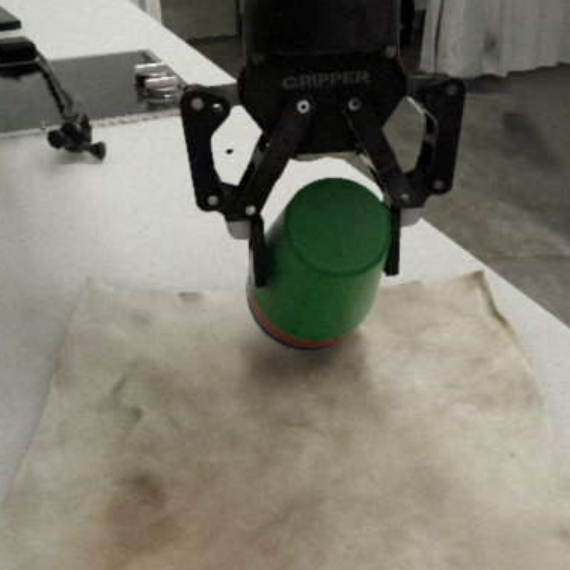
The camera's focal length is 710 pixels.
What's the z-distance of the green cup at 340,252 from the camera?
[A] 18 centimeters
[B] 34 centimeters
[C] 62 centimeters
[B]
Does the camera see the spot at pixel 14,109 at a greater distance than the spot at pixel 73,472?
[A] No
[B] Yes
[B]
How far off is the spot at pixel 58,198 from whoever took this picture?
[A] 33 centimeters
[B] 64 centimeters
[B]
